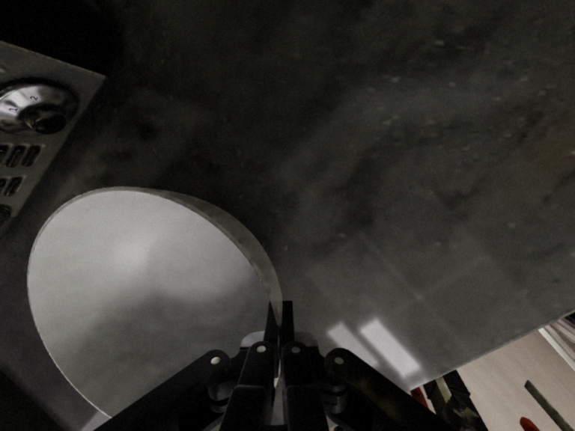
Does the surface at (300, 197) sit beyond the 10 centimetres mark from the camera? yes
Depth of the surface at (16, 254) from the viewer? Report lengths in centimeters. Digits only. 27.6
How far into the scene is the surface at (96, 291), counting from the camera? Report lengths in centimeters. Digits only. 19.1
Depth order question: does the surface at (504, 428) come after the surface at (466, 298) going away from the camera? yes
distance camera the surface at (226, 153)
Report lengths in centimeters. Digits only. 19.8
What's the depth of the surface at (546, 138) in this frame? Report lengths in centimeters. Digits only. 15.5
